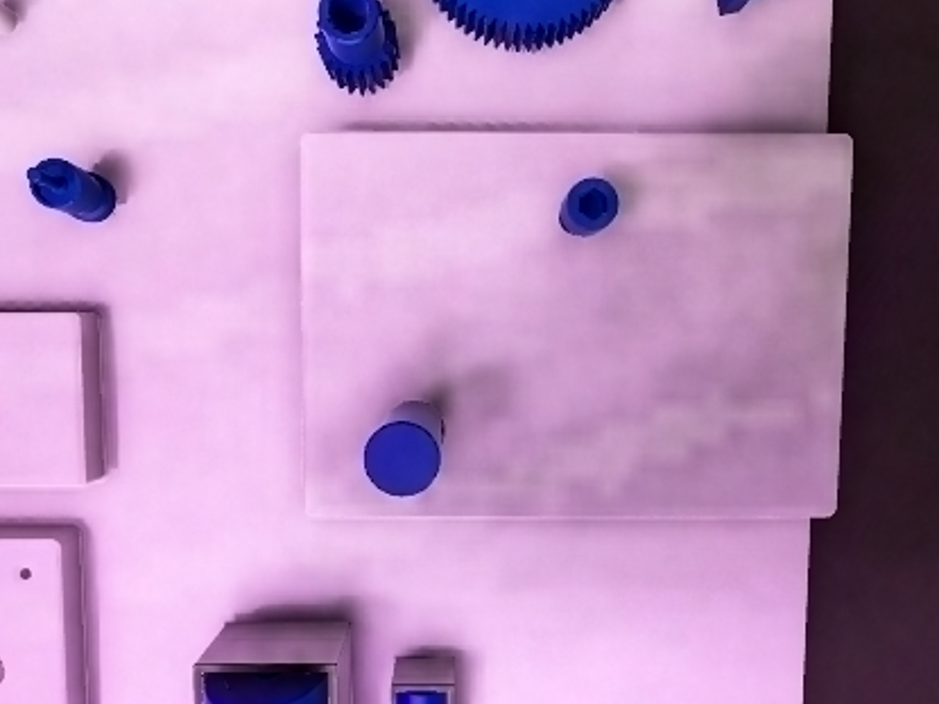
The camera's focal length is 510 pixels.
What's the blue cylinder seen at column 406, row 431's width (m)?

0.016

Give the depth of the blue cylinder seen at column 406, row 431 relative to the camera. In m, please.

0.105

